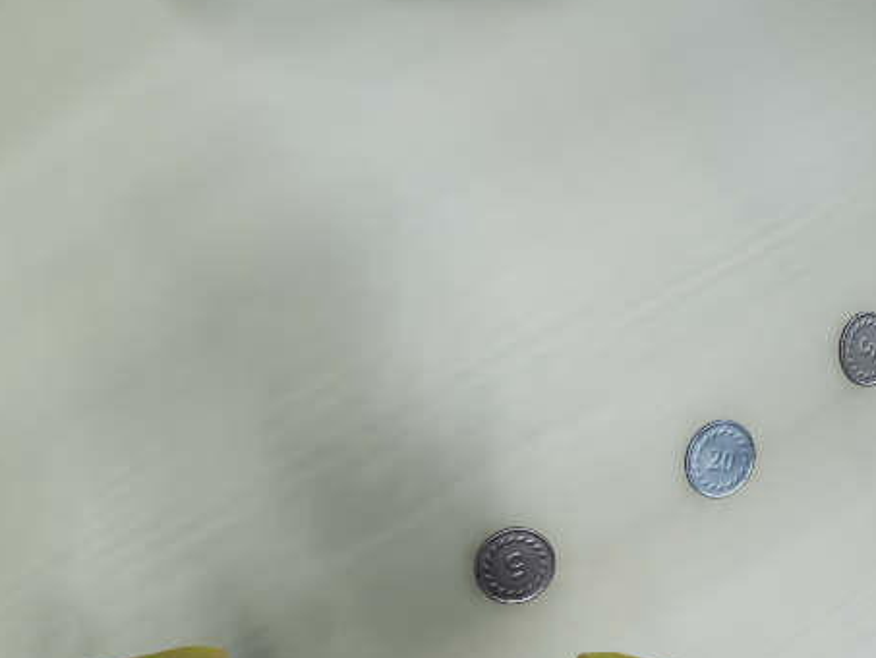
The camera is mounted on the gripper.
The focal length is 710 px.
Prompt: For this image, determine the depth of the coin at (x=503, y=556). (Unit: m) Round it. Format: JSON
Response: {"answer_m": 0.20}

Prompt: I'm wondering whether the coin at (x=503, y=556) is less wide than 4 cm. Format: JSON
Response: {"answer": true}

